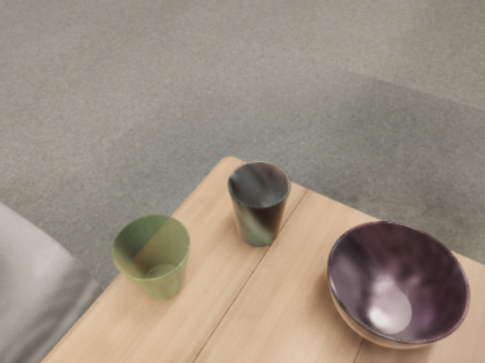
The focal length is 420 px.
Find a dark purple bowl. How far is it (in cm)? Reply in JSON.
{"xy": [380, 262], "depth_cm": 51.0}
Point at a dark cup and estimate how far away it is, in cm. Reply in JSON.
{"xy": [252, 214], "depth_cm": 49.0}
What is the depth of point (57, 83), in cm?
163.1
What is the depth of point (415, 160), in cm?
126.4
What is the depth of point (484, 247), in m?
1.05
